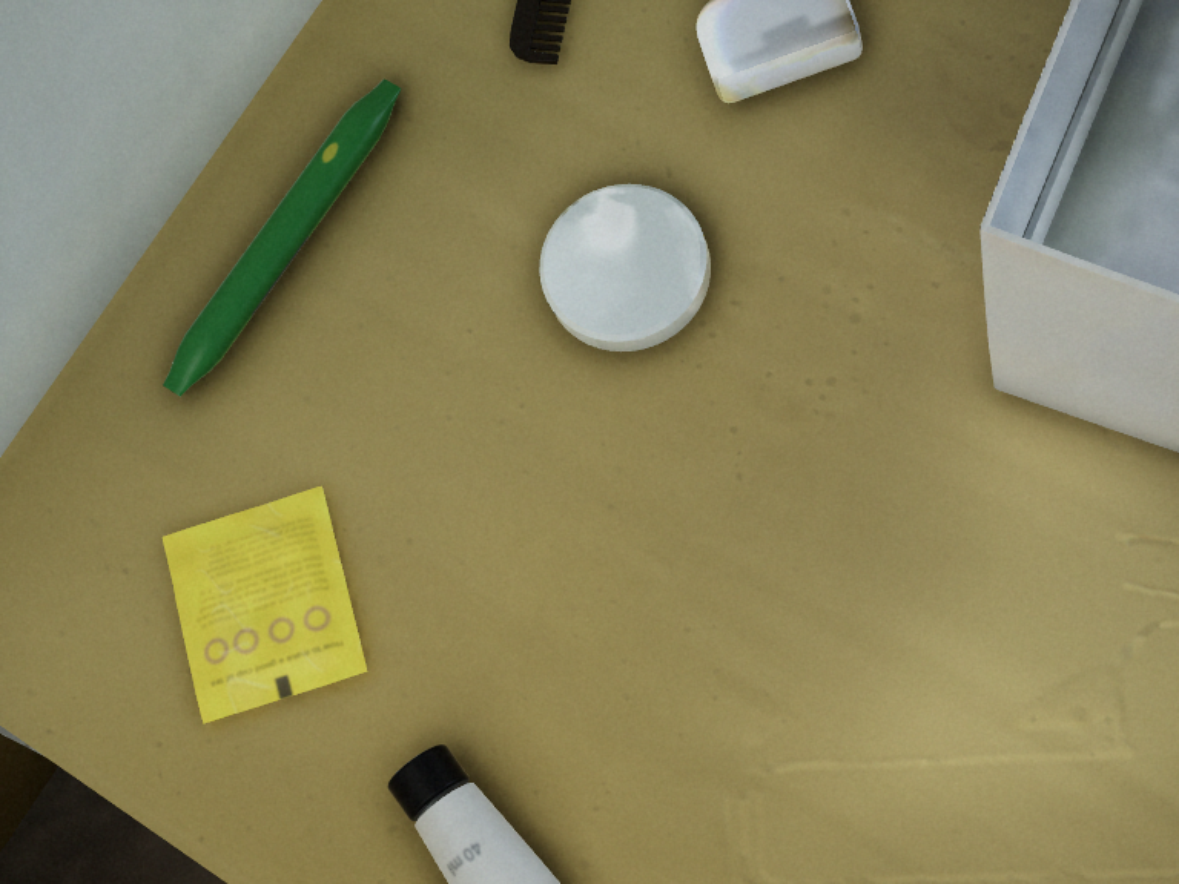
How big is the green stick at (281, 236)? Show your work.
Real size ~ 15.0 cm
Endpoints: (171, 391), (392, 82)
Size in the image = sqrt((392 - 171)**2 + (391 - 82)**2) = 380 px
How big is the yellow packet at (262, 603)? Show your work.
Real size ~ 7.5 cm
Endpoints: (239, 512), (286, 698)
Size in the image = sqrt((286 - 239)**2 + (698 - 512)**2) = 192 px
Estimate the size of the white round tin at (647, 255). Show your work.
Real size ~ 6.4 cm
Endpoints: (549, 305), (701, 229)
Size in the image = sqrt((701 - 549)**2 + (305 - 229)**2) = 170 px
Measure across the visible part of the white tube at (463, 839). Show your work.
Real size ~ 2.8 cm
Endpoints: (436, 862), (498, 810)
Size in the image = sqrt((498 - 436)**2 + (862 - 810)**2) = 81 px
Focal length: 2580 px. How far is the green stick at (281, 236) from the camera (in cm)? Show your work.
Distance = focal length * real size / size in the image = 2580 * 15.0 / 380 = 101.8 cm
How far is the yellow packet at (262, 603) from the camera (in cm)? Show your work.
Distance = focal length * real size / size in the image = 2580 * 7.5 / 192 = 100.8 cm
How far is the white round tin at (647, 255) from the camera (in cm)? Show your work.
Distance = focal length * real size / size in the image = 2580 * 6.4 / 170 = 97.1 cm
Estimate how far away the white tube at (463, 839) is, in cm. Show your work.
Distance = focal length * real size / size in the image = 2580 * 2.8 / 81 = 89.2 cm
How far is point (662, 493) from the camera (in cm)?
95.7
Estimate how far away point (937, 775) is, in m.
0.905
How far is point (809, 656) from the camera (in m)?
0.927
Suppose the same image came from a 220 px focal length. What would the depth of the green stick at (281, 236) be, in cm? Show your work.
Distance = focal length * real size / size in the image = 220 * 15.0 / 380 = 8.7 cm
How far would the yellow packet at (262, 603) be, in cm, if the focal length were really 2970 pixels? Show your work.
Distance = focal length * real size / size in the image = 2970 * 7.5 / 192 = 116.0 cm
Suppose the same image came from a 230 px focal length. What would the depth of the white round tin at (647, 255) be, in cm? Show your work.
Distance = focal length * real size / size in the image = 230 * 6.4 / 170 = 8.7 cm
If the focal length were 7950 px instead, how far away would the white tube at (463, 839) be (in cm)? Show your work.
Distance = focal length * real size / size in the image = 7950 * 2.8 / 81 = 274.8 cm
